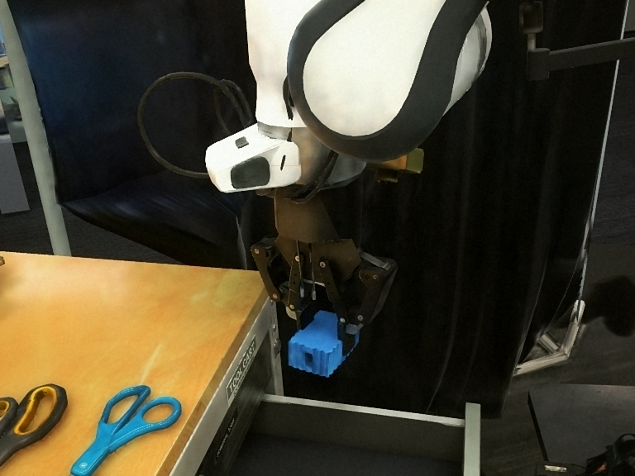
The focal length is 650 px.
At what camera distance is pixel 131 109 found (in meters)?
1.175

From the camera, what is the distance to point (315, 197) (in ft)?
1.675

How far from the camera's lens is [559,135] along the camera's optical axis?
5.430ft

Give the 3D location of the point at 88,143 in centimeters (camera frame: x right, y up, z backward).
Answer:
(-40.7, 16.9, -113.5)

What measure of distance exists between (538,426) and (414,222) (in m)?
0.847

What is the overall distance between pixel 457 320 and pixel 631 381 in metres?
0.617

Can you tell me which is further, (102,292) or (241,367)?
(102,292)

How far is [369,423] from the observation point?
78.1 cm

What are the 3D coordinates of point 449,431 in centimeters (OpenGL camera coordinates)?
(15.3, -22.5, -75.8)

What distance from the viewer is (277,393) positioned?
2.731 feet

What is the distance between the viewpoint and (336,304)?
1.874 ft

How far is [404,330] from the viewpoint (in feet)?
5.335

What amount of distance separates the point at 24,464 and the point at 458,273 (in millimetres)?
1251

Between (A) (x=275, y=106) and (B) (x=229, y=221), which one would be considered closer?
(A) (x=275, y=106)

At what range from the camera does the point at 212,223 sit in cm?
123.4

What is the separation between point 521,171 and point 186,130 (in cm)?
82.3

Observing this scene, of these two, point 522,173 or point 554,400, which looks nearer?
point 554,400

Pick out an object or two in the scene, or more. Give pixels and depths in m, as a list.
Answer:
- black handled scissors (12, 439): 0.526 m
- blue scissors (116, 438): 0.526 m
- blue foam sponge (321, 352): 0.577 m
